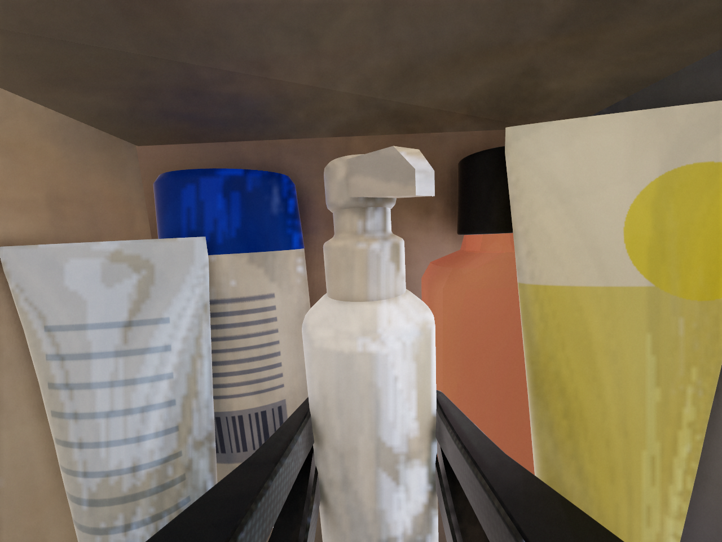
<question>what is distance between the spot at pixel (43, 88) and the white container located at (128, 385)
Answer in cm.</question>
<answer>9.9 centimetres</answer>
<question>What distance separates the spot at pixel (501, 82) from the white pump bottle located at (358, 410) (cm)?</question>
<answer>11.9 centimetres</answer>
<question>As seen in the photo, which lies farther from the camera: the white pump bottle located at (358, 410) or the spot at pixel (74, 196)?</question>
<answer>the spot at pixel (74, 196)</answer>
<question>Tell me the distance between the camera and the white container located at (128, 385). Answer in cm.</question>
<answer>6.4 centimetres</answer>
<question>Judging from the image, how far is the spot at pixel (595, 384) from the spot at pixel (212, 30) (cm)?</question>
<answer>13.6 centimetres</answer>
<question>I'd like the distance from the camera to the spot at pixel (484, 219). Answer in cm.</question>
<answer>9.8 centimetres</answer>
<question>Which is at less depth: the spot at pixel (323, 123) or the spot at pixel (501, 82)?</question>
<answer>the spot at pixel (501, 82)</answer>
